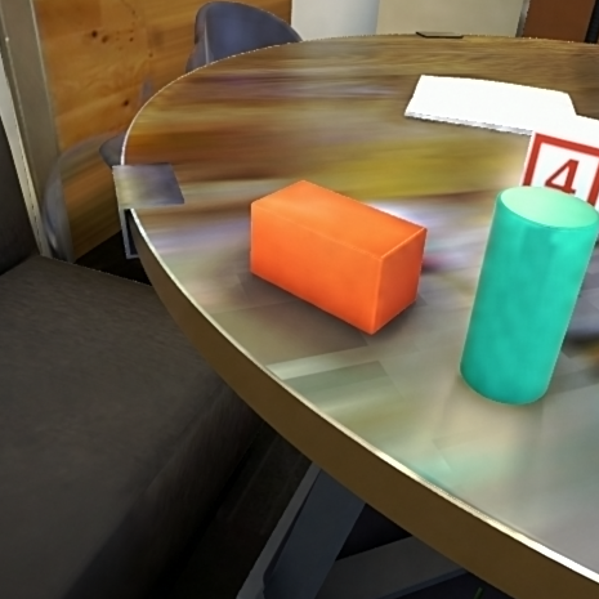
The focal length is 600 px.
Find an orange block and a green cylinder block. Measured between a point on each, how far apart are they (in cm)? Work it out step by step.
Orange block: pixel (338, 276), depth ~ 20.7 cm
Green cylinder block: pixel (501, 361), depth ~ 17.5 cm
Gap in the image plane ~ 5.4 cm
Depth gap = 20.7 - 17.5 = 3.2 cm
Distance = sqrt(gap in the image plane**2 + depth gap**2) = sqrt(5.4**2 + 3.2**2) = 6.3 cm
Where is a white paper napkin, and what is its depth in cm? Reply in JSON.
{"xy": [509, 106], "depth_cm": 46.0}
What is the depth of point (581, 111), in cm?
47.7
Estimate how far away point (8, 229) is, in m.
1.40
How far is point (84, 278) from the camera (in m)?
1.42
